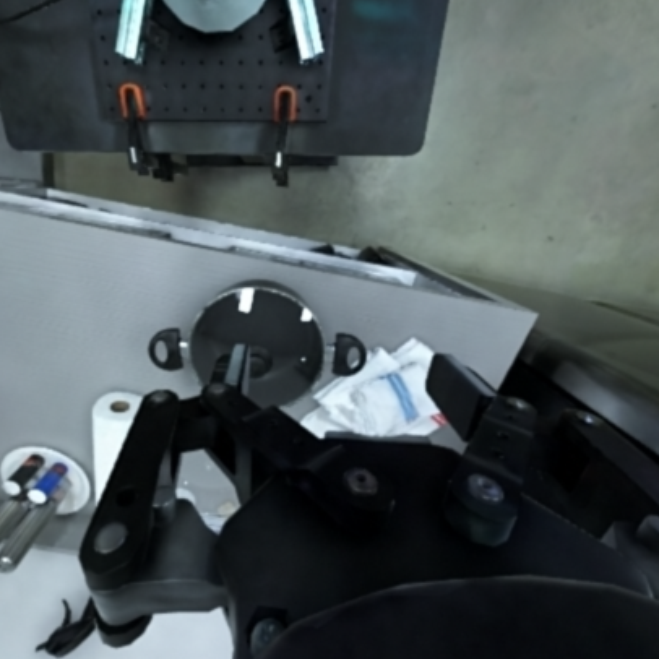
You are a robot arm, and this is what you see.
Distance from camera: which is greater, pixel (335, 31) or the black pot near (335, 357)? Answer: The black pot near (335, 357)
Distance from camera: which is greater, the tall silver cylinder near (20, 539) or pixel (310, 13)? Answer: The tall silver cylinder near (20, 539)
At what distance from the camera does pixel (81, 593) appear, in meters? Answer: 0.627 meters
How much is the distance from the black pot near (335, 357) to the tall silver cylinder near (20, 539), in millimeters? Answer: 769 millimeters
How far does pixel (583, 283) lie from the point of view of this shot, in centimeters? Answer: 182.1 centimeters
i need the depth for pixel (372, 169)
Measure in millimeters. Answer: 1451 millimeters
